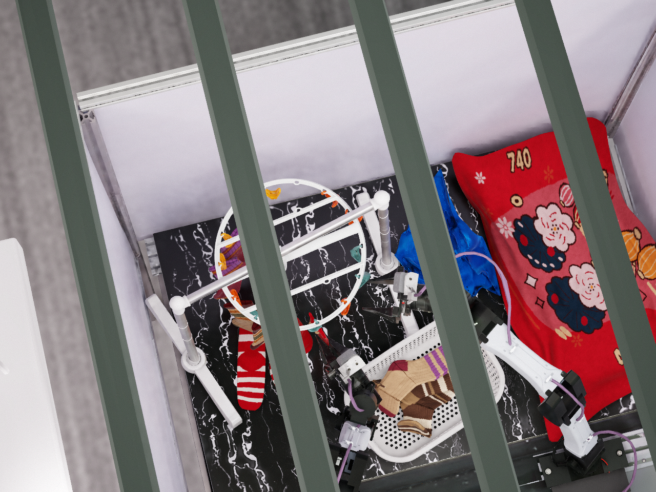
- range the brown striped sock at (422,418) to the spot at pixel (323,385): 0.25 metres
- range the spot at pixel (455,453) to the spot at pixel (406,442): 0.12 metres
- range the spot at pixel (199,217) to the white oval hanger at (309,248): 0.58 metres
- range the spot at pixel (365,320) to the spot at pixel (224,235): 0.54 metres
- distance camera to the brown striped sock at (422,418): 3.81 metres
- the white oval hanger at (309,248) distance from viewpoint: 3.46 metres
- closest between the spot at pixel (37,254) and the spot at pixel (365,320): the spot at pixel (365,320)
